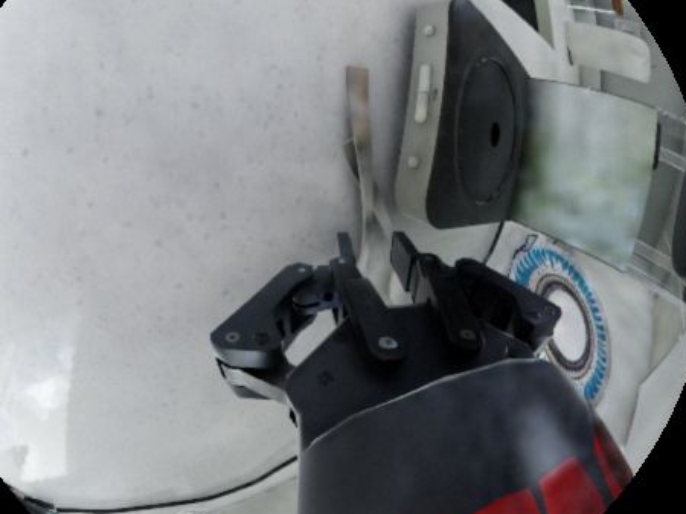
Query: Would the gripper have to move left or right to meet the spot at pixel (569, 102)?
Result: right
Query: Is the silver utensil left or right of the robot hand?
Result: left
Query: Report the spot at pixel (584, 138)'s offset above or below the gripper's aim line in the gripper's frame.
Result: 0.099 m up
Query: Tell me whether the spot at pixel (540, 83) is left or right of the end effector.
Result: right
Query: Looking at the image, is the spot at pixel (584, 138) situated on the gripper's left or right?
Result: right
